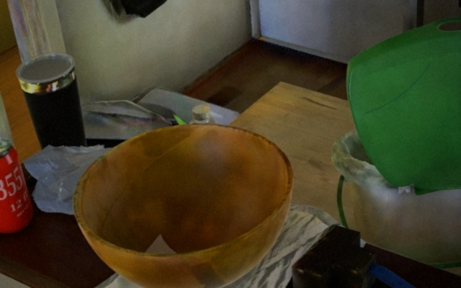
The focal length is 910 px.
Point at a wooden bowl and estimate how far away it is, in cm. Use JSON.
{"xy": [180, 237], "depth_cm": 126.1}
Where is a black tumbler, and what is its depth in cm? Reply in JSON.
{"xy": [57, 111], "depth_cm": 134.5}
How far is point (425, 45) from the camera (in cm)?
113.0
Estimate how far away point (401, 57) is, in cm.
113.7
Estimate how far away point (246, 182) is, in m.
1.26
